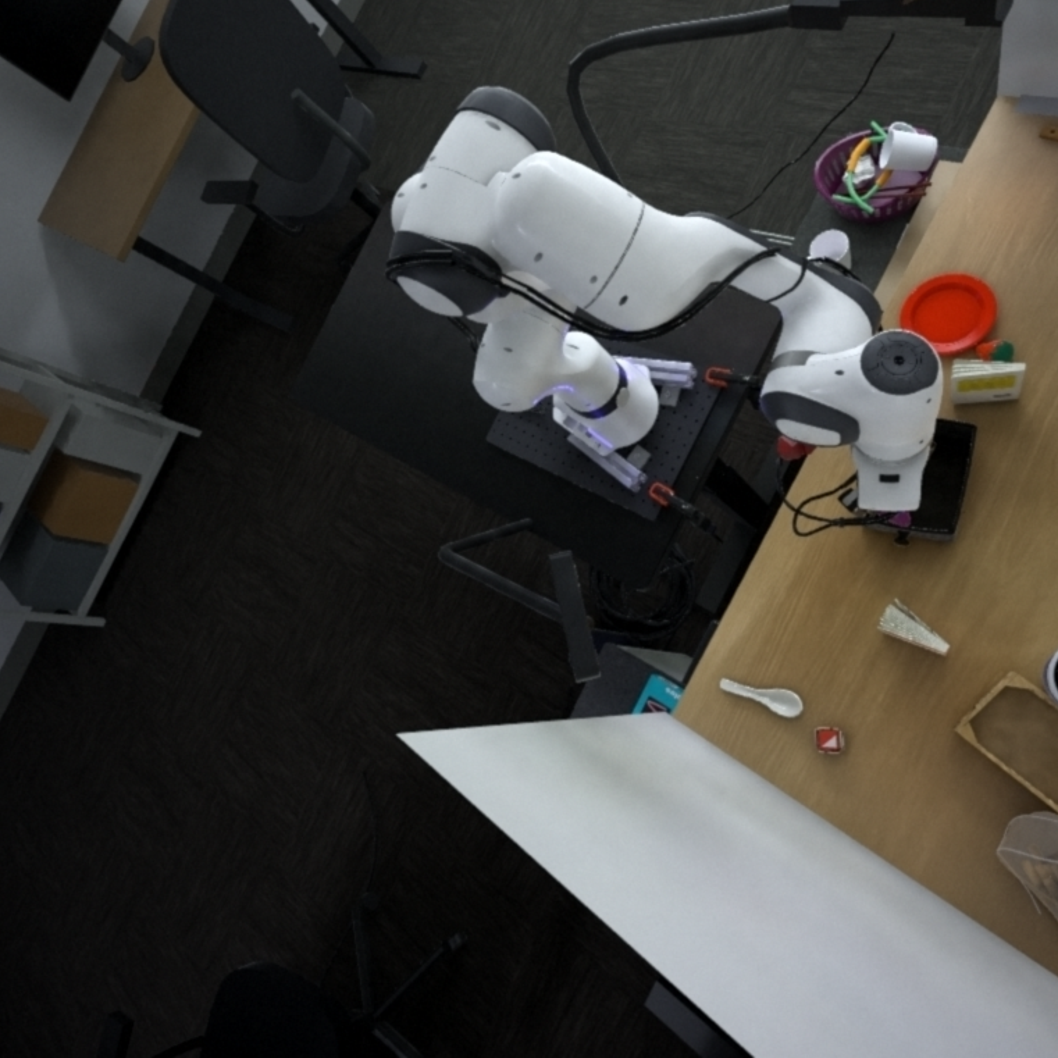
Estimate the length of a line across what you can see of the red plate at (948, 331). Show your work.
Actual span ≈ 13.6 cm
Edge pixels: (916, 287), (985, 335)
Span in pixels = √((985 − 916)² + (335 − 287)²) = 84 px
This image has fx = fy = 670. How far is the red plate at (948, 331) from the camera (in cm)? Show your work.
Distance from the camera = focal length × actual span / span in pixels = 670 × 13.6 / 84 = 108.5 cm
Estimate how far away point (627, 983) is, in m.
1.805
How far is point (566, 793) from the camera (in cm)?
63.7
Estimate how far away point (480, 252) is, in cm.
60.9
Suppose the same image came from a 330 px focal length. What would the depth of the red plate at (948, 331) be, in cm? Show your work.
Distance from the camera = focal length × actual span / span in pixels = 330 × 13.6 / 84 = 53.4 cm
